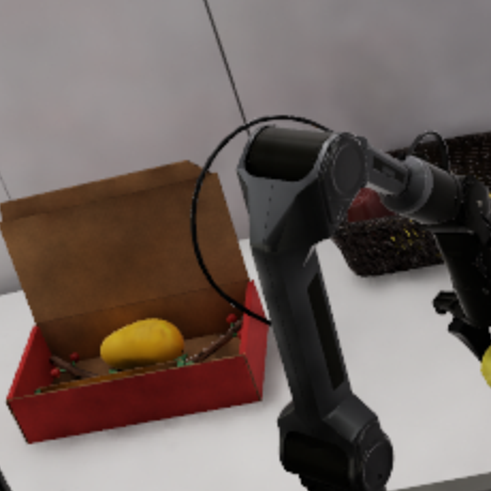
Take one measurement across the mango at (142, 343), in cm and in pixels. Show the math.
Physical size ~ 11.4 cm
Edge pixels: (100, 352), (181, 336)
Size in the image = sqrt((181 - 100)**2 + (352 - 336)**2) = 83 px
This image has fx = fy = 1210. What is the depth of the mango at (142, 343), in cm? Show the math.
Depth = focal length * physical size / size in the image = 1210 * 11.4 / 83 = 166.2 cm
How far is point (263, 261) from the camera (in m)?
1.028
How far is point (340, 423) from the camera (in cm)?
108.3
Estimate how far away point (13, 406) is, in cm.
153.2
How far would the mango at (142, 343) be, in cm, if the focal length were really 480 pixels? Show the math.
Depth = focal length * physical size / size in the image = 480 * 11.4 / 83 = 65.9 cm
